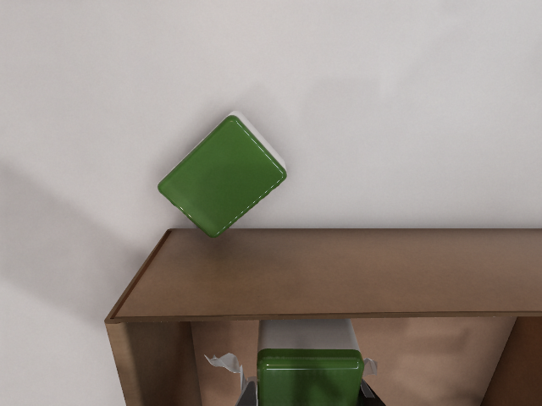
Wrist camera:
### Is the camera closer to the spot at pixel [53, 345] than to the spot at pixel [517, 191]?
no

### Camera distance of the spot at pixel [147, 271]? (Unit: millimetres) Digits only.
111

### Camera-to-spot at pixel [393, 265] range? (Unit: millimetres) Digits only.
115

